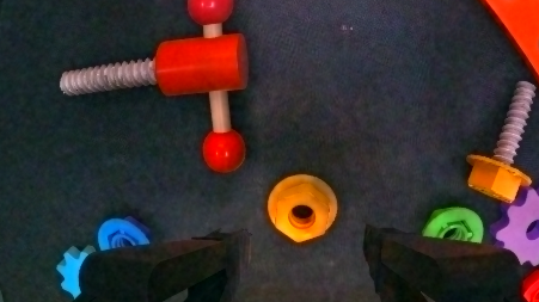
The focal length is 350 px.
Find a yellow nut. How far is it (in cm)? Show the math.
Location: (296, 188)
Endpoints: (274, 187), (329, 225)
Size in the image = sqrt((329 - 274)^2 + (225 - 187)^2) = 67 px
True size ≈ 3.4 cm
Depth = focal length * true size / size in the image = 350 * 3.4 / 67 = 17.8 cm
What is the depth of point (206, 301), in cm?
10.6
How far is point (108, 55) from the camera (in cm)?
15.3
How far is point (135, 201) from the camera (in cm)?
17.3
